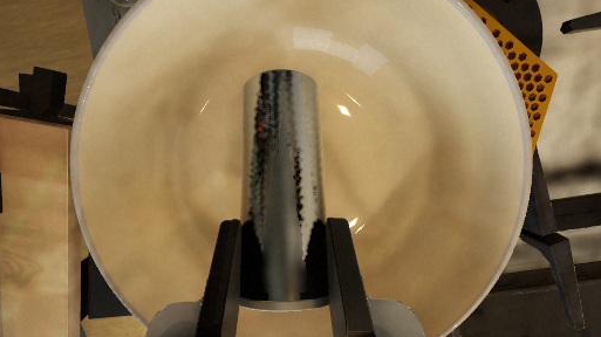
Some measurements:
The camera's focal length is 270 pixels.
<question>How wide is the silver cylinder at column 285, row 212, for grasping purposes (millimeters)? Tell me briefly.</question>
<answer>About 30 mm, judging by the image.</answer>
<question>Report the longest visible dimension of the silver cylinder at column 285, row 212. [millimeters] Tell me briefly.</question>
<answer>around 81 mm</answer>
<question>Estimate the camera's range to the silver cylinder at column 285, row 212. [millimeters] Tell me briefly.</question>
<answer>Approximately 86 mm.</answer>
